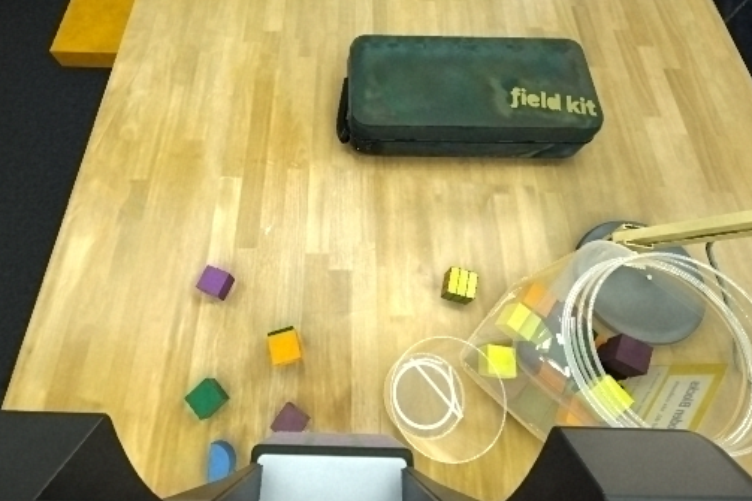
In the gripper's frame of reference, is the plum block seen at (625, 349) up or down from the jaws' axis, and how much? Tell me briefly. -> Move the gripper 7.6 centimeters down.
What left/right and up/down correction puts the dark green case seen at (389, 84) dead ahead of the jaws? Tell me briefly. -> Correction is 5.5 centimeters to the right and 13.8 centimeters up.
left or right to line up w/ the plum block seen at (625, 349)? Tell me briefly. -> My answer: right.
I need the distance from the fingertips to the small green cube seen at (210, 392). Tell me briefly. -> About 25.6 centimeters.
